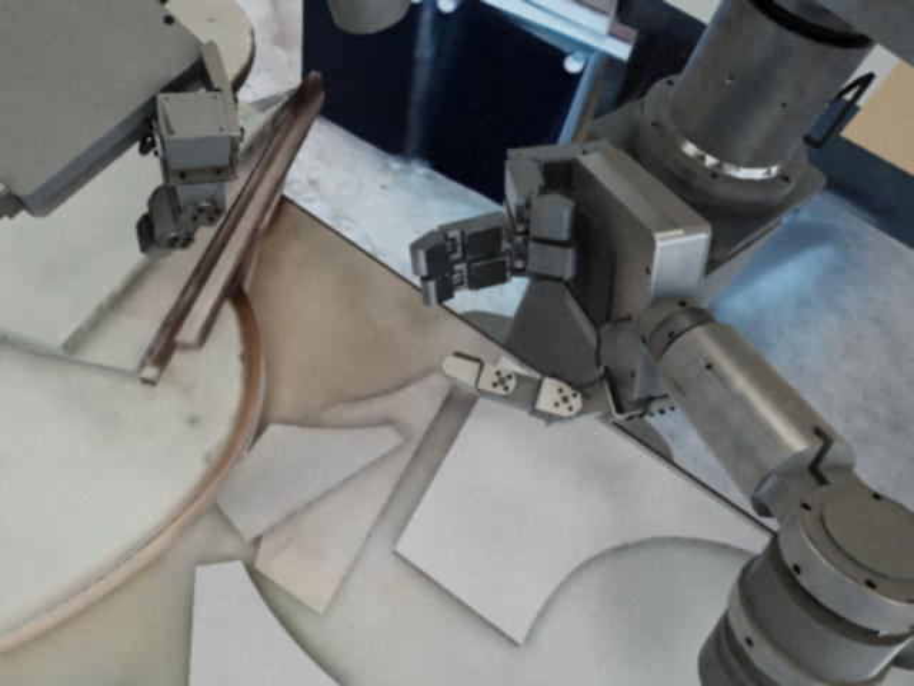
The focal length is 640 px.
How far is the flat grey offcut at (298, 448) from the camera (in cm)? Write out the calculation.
Actual span ≈ 6.8 cm
Edges: (283, 424), (327, 492)
Apparent span = √((327 − 283)² + (492 − 424)²) = 81 px
Depth = focal length × actual span ÷ apparent span = 640 × 6.8 ÷ 81 = 53.7 cm
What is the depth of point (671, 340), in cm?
35.2
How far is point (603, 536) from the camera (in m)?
0.523
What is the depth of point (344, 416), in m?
0.547
